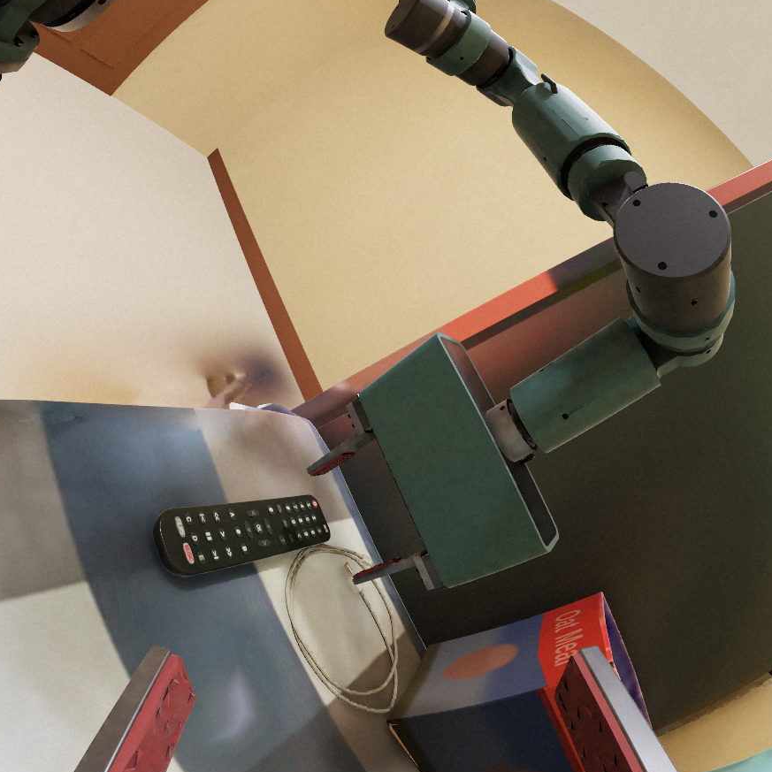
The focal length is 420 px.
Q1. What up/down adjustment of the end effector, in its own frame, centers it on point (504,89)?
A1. Move the gripper 11.4 inches up.

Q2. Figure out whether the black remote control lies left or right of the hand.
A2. Looks like left.

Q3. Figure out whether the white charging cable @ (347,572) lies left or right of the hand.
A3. Looks like left.

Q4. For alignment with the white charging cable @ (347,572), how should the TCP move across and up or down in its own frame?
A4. You'd move 1.1 inches left and 7.7 inches down.

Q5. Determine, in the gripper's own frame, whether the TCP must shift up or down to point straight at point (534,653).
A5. It's down in the gripper's frame.

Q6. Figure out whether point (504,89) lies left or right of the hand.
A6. Looks like right.

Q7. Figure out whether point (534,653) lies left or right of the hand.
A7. Looks like right.

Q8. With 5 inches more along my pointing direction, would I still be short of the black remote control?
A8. yes

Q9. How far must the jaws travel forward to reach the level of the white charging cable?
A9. Roughly 12.8 inches.

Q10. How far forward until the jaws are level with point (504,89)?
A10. 10.6 inches from the fingertips.

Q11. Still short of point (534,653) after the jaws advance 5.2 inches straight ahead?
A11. yes

